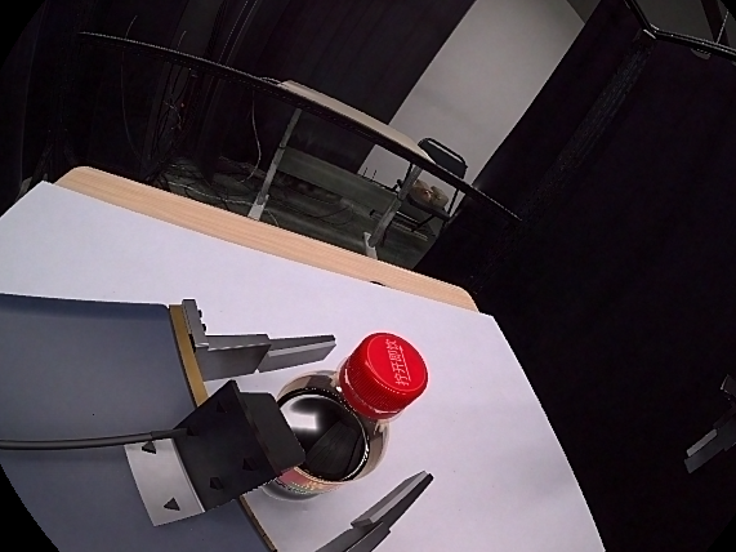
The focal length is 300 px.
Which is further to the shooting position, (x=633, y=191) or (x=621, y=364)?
(x=633, y=191)

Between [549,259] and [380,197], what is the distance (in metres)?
1.028

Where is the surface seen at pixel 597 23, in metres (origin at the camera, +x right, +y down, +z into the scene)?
(1.037, -1.155, 0.698)

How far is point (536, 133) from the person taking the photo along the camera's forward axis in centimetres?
108.5

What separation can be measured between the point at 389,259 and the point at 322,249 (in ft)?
5.084

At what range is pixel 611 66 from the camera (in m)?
0.803

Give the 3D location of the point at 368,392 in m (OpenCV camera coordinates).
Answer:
(0.000, 0.040, 0.096)

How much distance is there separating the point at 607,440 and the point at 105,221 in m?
1.691

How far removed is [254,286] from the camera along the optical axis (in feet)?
1.030

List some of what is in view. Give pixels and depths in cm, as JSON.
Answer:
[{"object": "red plastic bottle cap", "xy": [389, 383], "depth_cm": 9.5}]

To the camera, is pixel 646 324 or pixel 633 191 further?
pixel 633 191

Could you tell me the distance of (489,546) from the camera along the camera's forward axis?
187 millimetres

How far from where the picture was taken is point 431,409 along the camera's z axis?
30.4cm

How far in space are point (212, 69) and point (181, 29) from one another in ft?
1.499

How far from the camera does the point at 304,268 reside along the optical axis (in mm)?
382

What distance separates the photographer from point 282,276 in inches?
13.78

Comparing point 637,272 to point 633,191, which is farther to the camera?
point 633,191

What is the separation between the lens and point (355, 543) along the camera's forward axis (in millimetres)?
80
